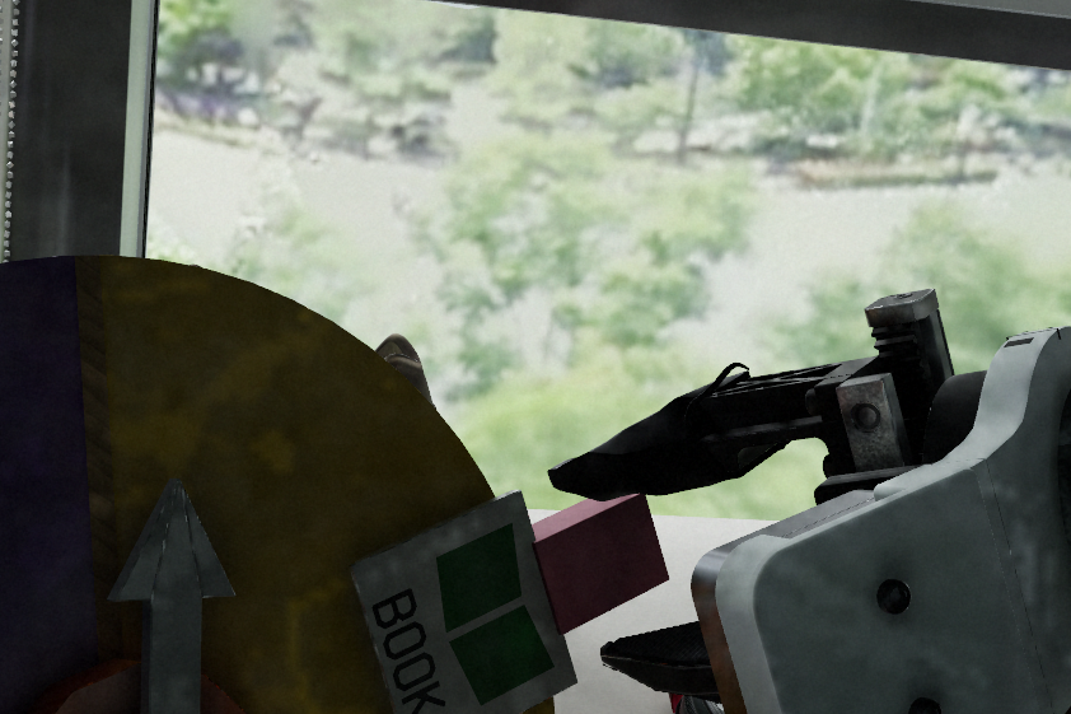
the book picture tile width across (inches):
1.8
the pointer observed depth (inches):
12.6
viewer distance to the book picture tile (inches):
14.9
